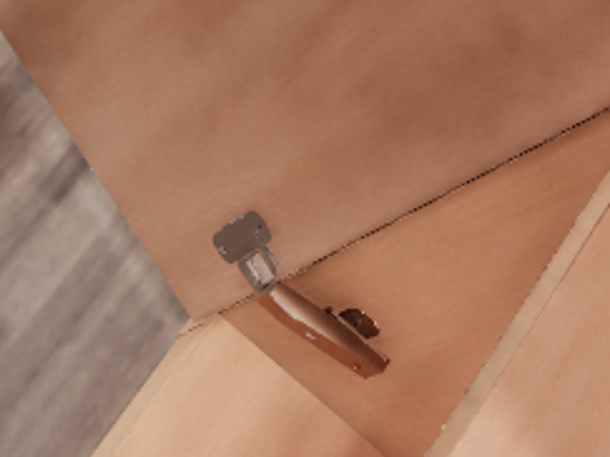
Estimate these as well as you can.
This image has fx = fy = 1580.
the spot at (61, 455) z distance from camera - 0.963 m
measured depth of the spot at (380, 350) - 0.878 m
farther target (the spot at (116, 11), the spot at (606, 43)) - the spot at (116, 11)
